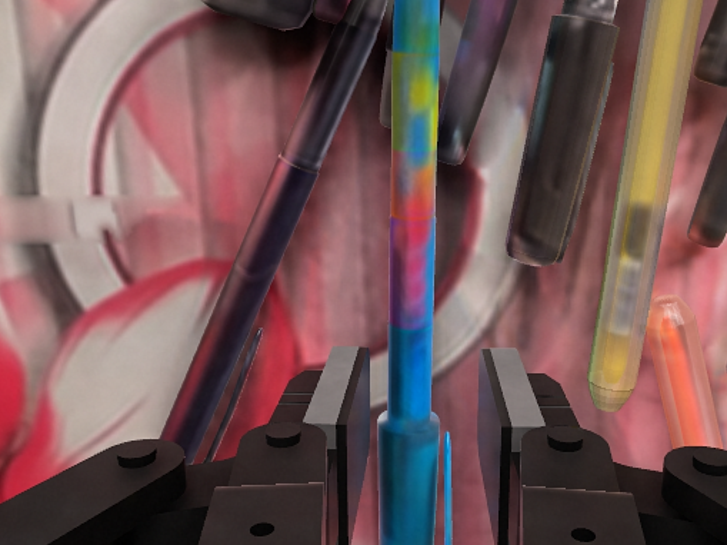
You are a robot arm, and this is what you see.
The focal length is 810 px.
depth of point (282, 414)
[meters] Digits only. 0.133
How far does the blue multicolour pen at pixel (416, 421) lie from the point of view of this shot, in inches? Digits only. 6.6
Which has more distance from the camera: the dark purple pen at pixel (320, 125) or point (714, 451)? dark purple pen at pixel (320, 125)
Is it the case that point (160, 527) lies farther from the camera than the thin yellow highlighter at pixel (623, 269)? No.
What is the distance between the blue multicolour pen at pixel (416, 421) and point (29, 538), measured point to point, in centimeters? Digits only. 8.9
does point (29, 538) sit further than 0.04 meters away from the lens Yes.
